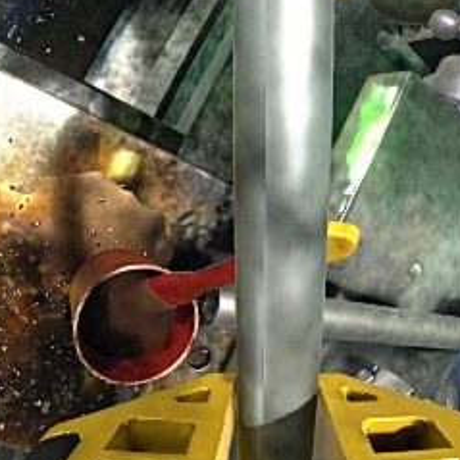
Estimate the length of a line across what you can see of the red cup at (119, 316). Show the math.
True size ≈ 6.2 cm
Endpoints: (71, 316), (198, 316)
Size in pixels = 198 - 71 = 127 px
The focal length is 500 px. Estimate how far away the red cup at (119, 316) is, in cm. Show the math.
Distance from the camera = focal length × true size / size in pixels = 500 × 6.2 / 127 = 24.4 cm
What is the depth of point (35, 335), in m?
0.270
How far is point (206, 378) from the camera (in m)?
0.087
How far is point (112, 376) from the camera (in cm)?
23.5
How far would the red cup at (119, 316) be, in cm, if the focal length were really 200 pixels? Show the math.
Distance from the camera = focal length × true size / size in pixels = 200 × 6.2 / 127 = 9.8 cm
